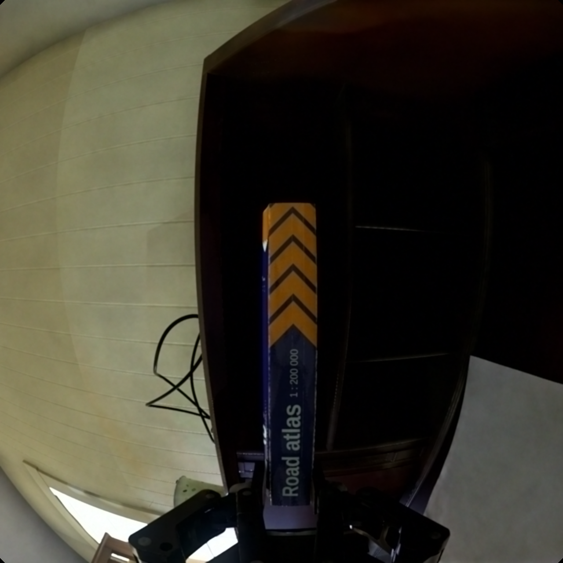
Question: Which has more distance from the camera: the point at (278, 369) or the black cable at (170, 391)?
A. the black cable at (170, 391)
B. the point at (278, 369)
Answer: A

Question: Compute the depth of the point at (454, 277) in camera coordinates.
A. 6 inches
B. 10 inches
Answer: B

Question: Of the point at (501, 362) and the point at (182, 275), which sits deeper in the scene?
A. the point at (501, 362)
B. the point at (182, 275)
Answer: B

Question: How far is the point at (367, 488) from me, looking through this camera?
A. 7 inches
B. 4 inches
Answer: B

